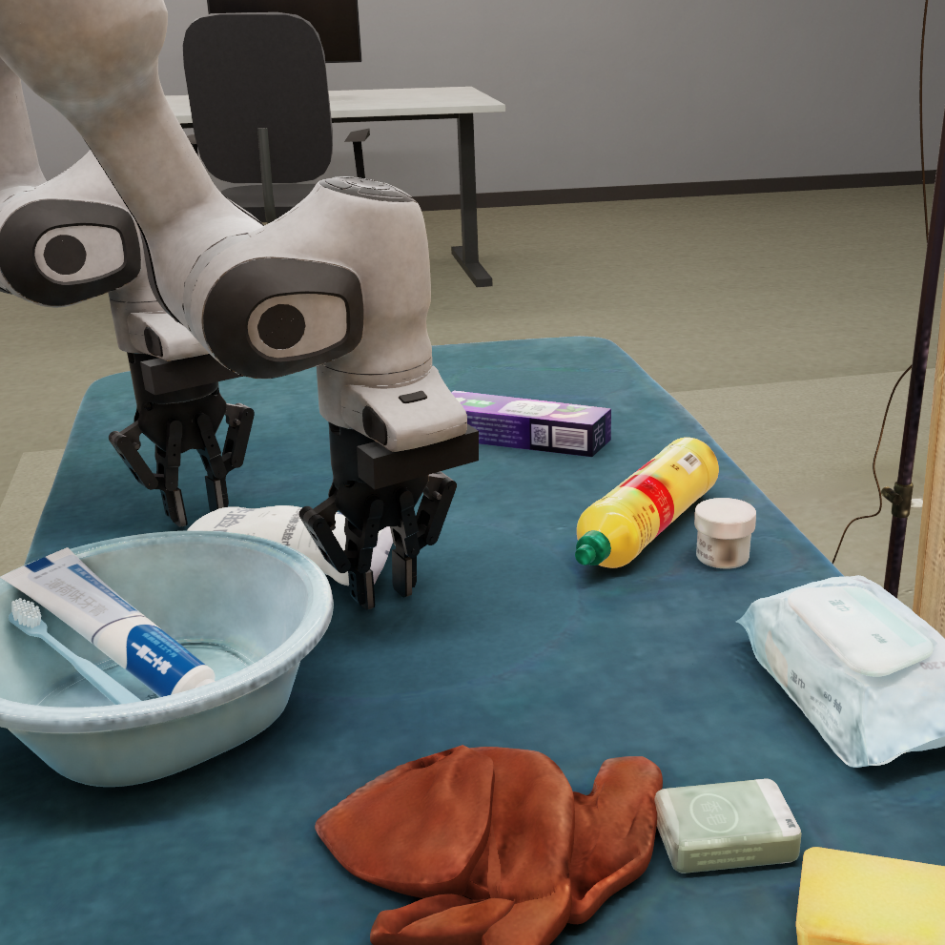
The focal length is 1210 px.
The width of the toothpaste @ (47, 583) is 4 centimetres.
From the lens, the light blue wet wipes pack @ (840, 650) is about 82 centimetres away.
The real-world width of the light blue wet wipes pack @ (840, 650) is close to 11 centimetres.
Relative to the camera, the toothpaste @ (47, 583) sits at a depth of 89 centimetres.
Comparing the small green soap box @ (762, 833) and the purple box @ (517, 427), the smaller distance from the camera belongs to the small green soap box.
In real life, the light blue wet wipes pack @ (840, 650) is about 15 centimetres long.
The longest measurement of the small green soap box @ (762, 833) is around 8 centimetres.
